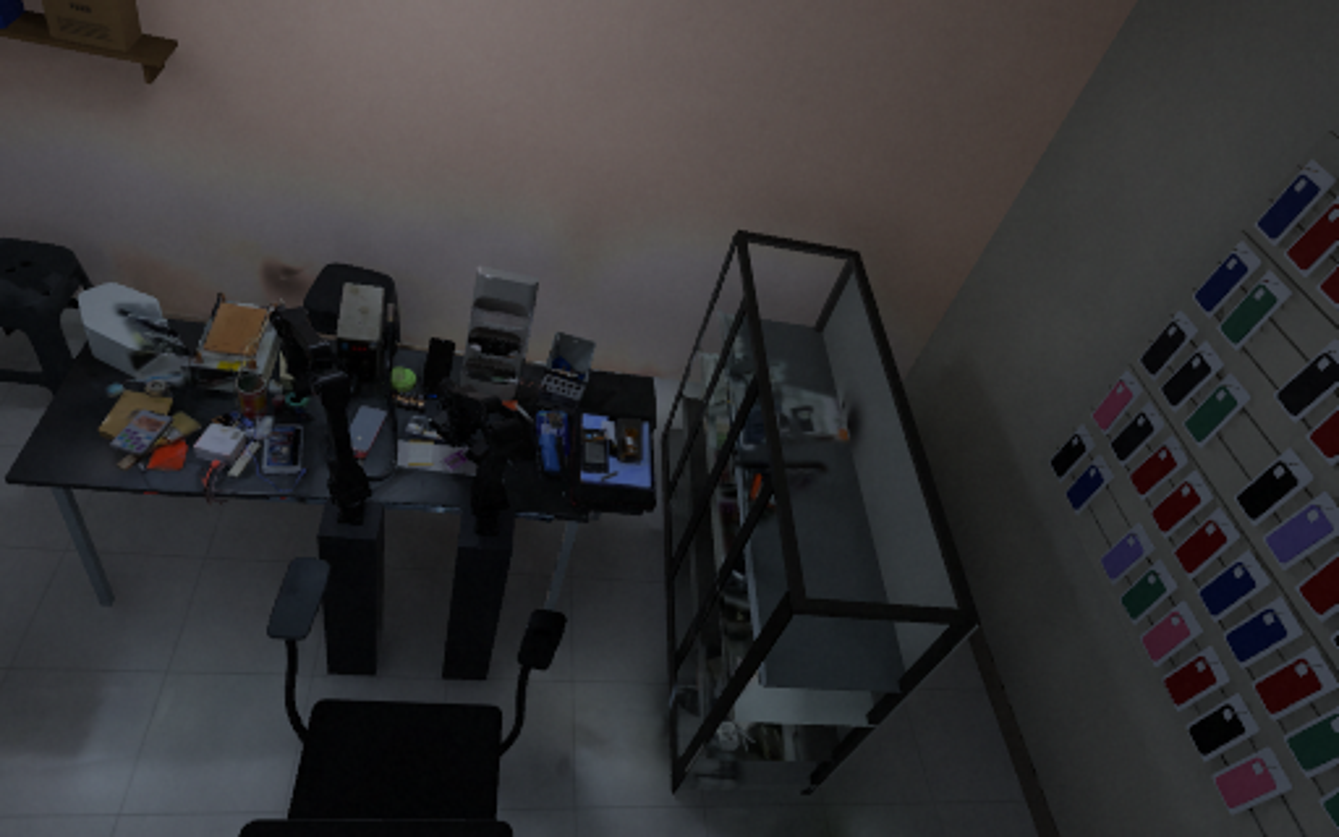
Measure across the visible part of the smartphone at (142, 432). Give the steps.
Real size ≈ 13.3 cm
Opposite edges: (124, 452), (160, 413)
Apparent size = √((160 − 124)² + (452 − 413)²) = 53 px
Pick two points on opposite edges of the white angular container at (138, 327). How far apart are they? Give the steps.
Real size ≈ 22.5 cm
Opposite edges: (122, 371), (151, 295)
Apparent size = √((151 − 122)² + (371 − 295)²) = 81 px
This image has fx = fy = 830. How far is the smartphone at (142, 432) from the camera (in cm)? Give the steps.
Depth = focal length × real size / apparent size = 830 × 13.3 / 53 = 208.3 cm
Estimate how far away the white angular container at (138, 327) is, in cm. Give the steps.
Depth = focal length × real size / apparent size = 830 × 22.5 / 81 = 230.6 cm
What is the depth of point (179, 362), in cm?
220.3
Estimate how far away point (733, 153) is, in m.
3.088
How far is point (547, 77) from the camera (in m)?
2.829
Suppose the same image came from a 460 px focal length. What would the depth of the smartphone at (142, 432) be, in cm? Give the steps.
Depth = focal length × real size / apparent size = 460 × 13.3 / 53 = 115.4 cm
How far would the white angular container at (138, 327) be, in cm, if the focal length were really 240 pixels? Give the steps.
Depth = focal length × real size / apparent size = 240 × 22.5 / 81 = 66.7 cm
